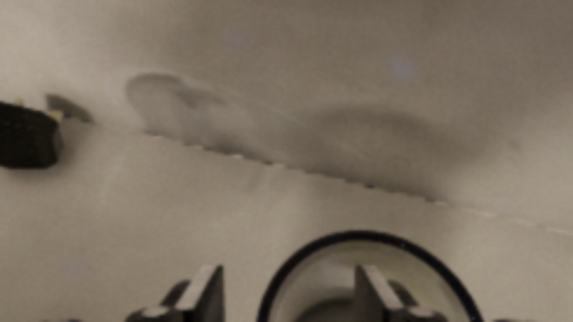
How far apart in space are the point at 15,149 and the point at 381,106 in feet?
0.845

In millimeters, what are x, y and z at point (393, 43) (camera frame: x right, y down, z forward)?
(53, -58, 197)

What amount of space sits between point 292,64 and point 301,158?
8.6cm

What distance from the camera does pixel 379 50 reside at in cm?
20.3

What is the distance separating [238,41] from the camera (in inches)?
8.83

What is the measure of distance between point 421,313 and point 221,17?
183 mm

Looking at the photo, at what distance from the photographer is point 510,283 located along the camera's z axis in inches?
9.89

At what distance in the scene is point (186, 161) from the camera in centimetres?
31.2

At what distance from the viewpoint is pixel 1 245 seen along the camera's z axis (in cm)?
26.9

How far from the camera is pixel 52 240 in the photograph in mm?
271

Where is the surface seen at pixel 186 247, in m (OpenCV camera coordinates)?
(-0.067, 0.059, 0.267)

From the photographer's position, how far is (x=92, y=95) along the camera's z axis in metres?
0.306

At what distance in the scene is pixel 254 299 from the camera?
0.246m

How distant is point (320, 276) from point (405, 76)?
114 mm
